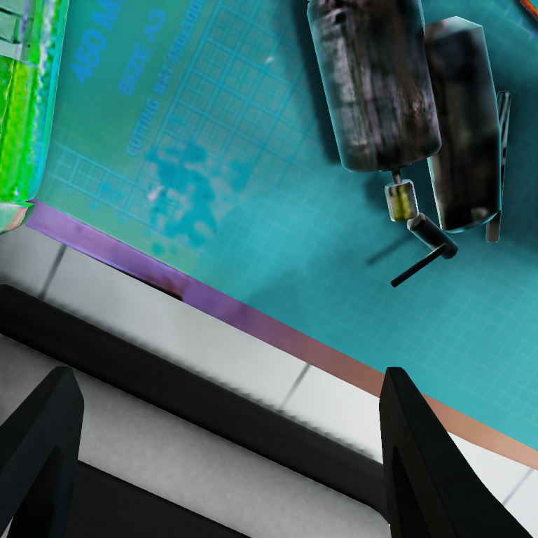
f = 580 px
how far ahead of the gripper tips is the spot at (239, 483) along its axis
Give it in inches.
6.5 inches
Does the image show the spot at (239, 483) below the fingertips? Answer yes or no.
yes
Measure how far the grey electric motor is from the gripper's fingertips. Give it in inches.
3.1 inches
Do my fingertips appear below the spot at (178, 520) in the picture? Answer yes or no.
no
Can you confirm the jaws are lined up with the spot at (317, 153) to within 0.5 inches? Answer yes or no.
no
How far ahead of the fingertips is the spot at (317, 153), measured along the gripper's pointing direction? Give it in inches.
3.3 inches
